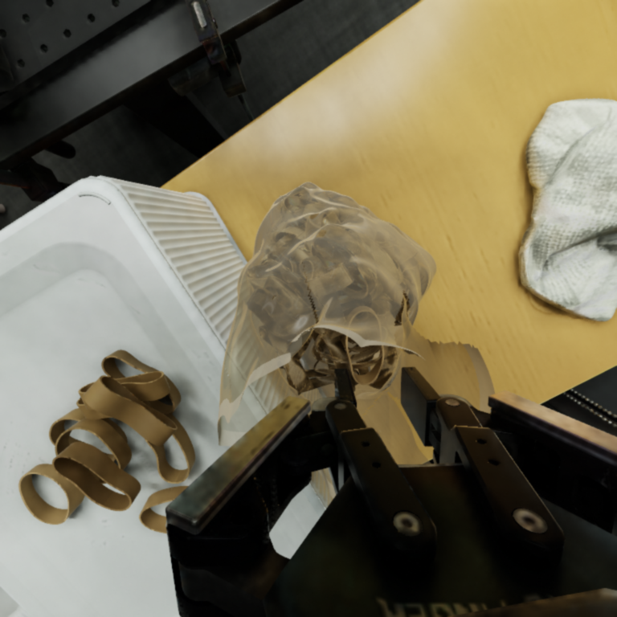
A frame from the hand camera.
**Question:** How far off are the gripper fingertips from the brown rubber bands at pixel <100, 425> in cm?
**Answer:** 18.2 cm

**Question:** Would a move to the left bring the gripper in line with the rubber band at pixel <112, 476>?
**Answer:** yes

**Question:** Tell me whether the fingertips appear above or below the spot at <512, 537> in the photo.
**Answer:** above

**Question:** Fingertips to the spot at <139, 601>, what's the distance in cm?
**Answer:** 28.7 cm

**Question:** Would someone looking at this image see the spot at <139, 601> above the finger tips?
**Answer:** no

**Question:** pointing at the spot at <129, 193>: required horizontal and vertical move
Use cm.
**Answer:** 14.5 cm left, 10.5 cm up

